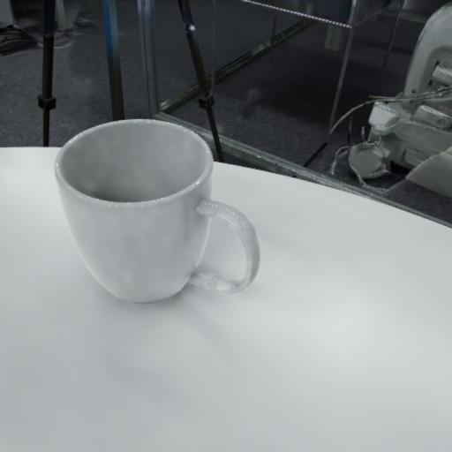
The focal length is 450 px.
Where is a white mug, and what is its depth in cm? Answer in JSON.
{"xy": [154, 249], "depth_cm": 25.0}
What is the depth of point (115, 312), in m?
0.298
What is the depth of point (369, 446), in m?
0.241
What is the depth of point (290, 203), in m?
0.391
